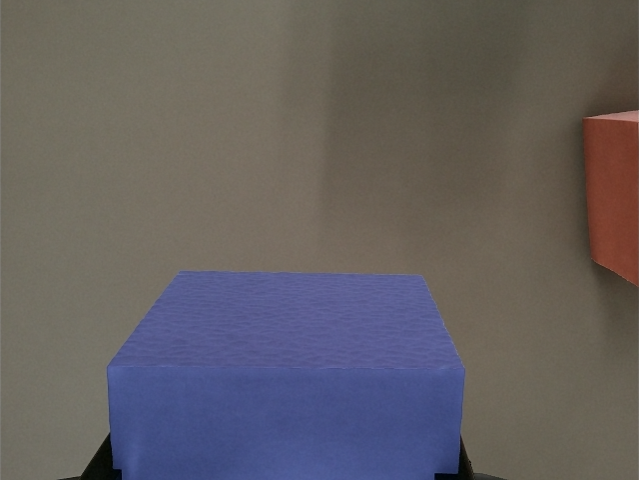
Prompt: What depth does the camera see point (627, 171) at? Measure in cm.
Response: 27.0 centimeters.

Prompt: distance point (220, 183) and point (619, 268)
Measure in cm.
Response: 16.7 centimeters.

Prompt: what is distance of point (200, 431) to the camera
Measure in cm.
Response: 12.5 centimeters.

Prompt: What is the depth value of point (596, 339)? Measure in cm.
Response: 33.1 centimeters.

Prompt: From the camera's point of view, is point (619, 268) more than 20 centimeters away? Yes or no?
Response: Yes.

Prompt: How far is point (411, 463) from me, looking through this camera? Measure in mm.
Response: 126 millimeters.

